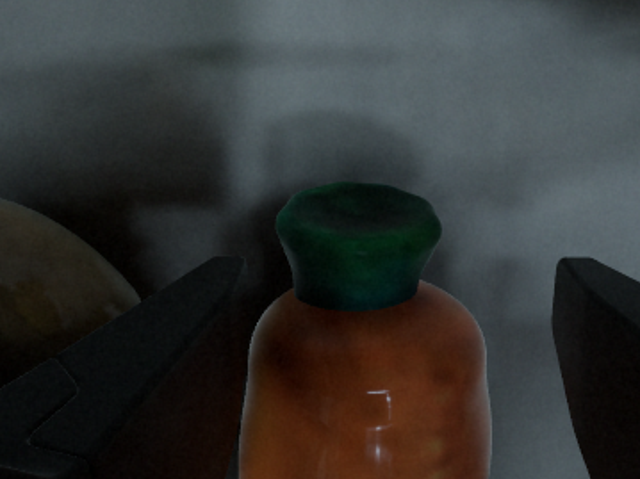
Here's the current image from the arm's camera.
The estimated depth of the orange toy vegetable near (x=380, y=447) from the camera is 0.108 metres.
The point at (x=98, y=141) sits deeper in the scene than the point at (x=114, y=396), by 0.053 metres.
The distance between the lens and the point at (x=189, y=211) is 0.131 metres.
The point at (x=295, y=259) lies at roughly 0.113 metres from the camera.
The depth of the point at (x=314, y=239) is 0.110 metres.
